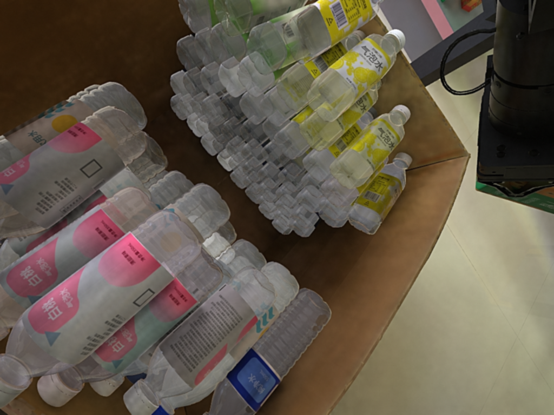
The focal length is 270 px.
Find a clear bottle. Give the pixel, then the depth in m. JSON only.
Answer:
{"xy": [317, 36], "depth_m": 0.328}

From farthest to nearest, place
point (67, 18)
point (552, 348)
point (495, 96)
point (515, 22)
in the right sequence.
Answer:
point (552, 348)
point (67, 18)
point (495, 96)
point (515, 22)

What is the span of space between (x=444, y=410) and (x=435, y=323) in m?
0.303

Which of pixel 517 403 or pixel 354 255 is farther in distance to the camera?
pixel 517 403

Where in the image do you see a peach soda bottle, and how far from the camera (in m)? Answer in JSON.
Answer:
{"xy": [178, 363], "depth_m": 0.251}

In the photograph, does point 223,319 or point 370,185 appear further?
point 370,185

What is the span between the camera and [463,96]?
119.9 cm

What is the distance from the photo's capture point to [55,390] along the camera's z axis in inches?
8.77

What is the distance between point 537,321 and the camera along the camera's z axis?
49.00 inches

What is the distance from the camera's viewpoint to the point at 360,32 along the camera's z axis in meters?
0.426

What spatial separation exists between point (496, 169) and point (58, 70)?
48.9 centimetres

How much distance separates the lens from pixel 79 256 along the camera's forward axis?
228 millimetres

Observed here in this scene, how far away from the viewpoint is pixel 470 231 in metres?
1.126

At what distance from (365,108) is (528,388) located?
153.2 centimetres

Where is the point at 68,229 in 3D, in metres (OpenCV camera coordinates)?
(-0.181, 0.020, 0.235)

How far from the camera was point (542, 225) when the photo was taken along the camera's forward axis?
4.411 feet

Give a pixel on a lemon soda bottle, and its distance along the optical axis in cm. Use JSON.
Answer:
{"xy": [393, 180], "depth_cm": 49.0}

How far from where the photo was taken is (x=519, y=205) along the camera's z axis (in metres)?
1.283

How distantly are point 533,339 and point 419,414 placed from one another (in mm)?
737

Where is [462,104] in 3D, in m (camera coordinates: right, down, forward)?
(0.819, -0.456, 1.192)
